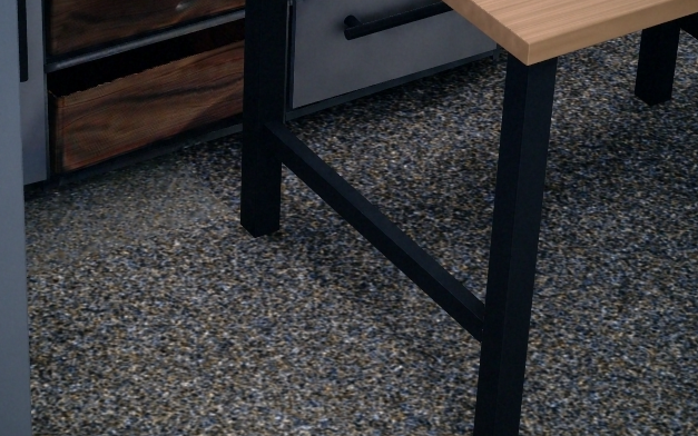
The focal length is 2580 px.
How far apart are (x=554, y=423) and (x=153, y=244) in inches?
21.47

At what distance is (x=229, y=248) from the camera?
3014mm

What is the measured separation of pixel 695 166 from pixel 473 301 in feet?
2.036

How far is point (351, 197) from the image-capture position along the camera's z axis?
2830mm

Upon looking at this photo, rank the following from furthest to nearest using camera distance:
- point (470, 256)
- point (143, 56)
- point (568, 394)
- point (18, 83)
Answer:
point (143, 56) > point (470, 256) > point (568, 394) > point (18, 83)

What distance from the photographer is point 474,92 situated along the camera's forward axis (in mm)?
3322

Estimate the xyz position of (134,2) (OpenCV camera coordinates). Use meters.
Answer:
(-0.252, -0.252, 3.018)

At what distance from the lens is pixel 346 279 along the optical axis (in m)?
2.973

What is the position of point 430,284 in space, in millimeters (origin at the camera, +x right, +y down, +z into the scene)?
(86, 70, 2724)

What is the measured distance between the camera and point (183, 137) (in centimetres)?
316.9

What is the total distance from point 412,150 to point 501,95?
18.2 centimetres

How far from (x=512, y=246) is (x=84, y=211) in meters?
0.700

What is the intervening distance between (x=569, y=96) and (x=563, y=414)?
0.655 metres

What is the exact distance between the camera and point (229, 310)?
9.562ft

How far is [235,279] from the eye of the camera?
9.724 feet

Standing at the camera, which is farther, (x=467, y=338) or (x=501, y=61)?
(x=501, y=61)

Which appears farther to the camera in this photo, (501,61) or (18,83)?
(501,61)

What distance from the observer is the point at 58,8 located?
2.962 meters

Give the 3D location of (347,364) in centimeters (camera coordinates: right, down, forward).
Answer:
(-0.1, 16.1, 284.3)

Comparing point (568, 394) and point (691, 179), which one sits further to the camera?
point (691, 179)

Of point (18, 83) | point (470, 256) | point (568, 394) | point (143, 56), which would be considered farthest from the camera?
point (143, 56)

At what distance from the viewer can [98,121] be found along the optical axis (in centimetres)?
308.2

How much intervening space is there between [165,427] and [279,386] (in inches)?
5.62
